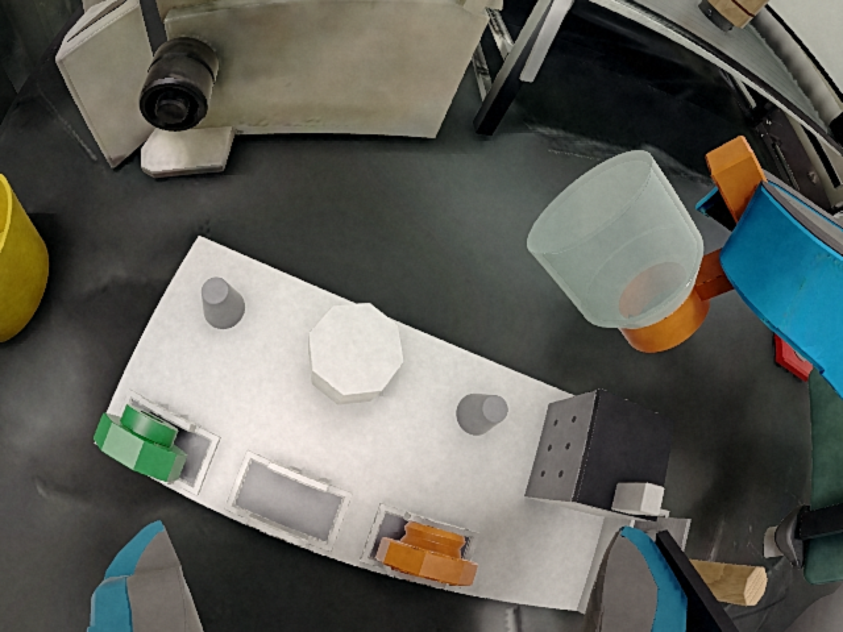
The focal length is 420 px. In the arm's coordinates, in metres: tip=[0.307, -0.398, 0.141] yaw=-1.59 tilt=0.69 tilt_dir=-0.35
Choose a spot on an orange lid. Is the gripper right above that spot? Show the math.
Orange lid: pixel (419, 543)
Spot straight below the gripper: (365, 528)
Error right in the picture ≈ 0.019 m
Error up in the picture ≈ -0.002 m
Picture right, in the arm's axes = (cos(yaw), sin(yaw)) = (cos(-1.59), sin(-1.59)) = (-0.019, -1.000)
Picture up, in the arm's axes = (-sin(yaw), cos(yaw)) = (1.000, -0.019)
Move = error right * picture right + error up * picture up = 0.019 * (-0.019, -1.000) + (-0.002) * (1.000, -0.019) = (-0.002, -0.019) m
Goal = tip + move = (0.307, -0.398) + (-0.002, -0.019) = (0.305, -0.417) m
Distance to move = sqrt((-0.002)^2 + (-0.019)^2) = 0.019 m
Lined up (within 0.02 m)? 0.019 < 0.02, so yes
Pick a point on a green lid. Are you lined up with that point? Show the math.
Green lid: pixel (137, 433)
Spot straight below the gripper: (365, 528)
Error right in the picture ≈ -0.107 m
Error up in the picture ≈ 0.039 m
Picture right, in the arm's axes = (cos(yaw), sin(yaw)) = (cos(-1.59), sin(-1.59)) = (-0.019, -1.000)
Picture up, in the arm's axes = (-sin(yaw), cos(yaw)) = (1.000, -0.019)
Move = error right * picture right + error up * picture up = -0.107 * (-0.019, -1.000) + 0.039 * (1.000, -0.019) = (0.041, 0.106) m
Goal = tip + move = (0.307, -0.398) + (0.041, 0.106) = (0.348, -0.292) m
Distance to move = sqrt(0.041^2 + 0.106^2) = 0.114 m
Lined up (within 0.02 m)? 0.114 >= 0.02, so no
